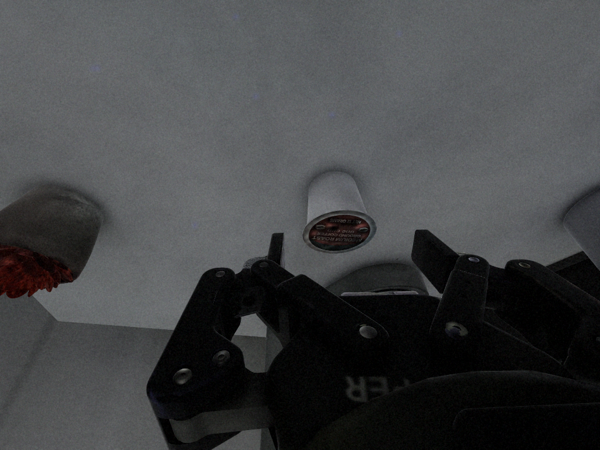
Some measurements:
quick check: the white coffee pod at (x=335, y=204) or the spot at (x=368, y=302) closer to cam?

spot at (x=368, y=302)

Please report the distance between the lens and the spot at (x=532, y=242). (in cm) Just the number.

27.2

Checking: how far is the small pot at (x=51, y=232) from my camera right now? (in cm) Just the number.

16.9

